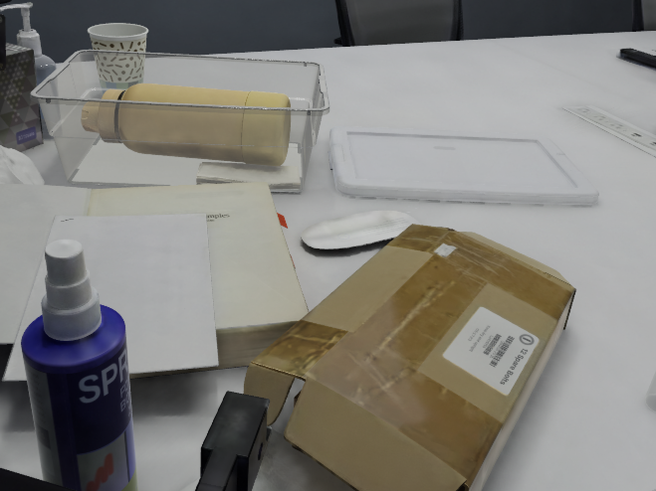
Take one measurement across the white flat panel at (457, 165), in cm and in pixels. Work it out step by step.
Physical span ~ 34.0 cm
Opposite edges: (329, 160), (581, 171)
Span in pixels = sqrt((581 - 329)**2 + (171 - 160)**2) = 252 px
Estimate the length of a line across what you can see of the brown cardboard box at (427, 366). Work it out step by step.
Physical span ~ 16.3 cm
Opposite edges: (314, 308), (520, 414)
Span in pixels = sqrt((520 - 314)**2 + (414 - 308)**2) = 232 px
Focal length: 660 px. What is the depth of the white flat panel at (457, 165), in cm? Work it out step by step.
Distance from the camera = focal length * physical span / span in pixels = 660 * 34.0 / 252 = 89.0 cm
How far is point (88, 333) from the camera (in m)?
0.33
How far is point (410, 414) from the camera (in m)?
0.41
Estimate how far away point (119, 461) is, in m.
0.37
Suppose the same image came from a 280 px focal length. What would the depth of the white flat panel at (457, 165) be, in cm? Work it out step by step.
Distance from the camera = focal length * physical span / span in pixels = 280 * 34.0 / 252 = 37.8 cm
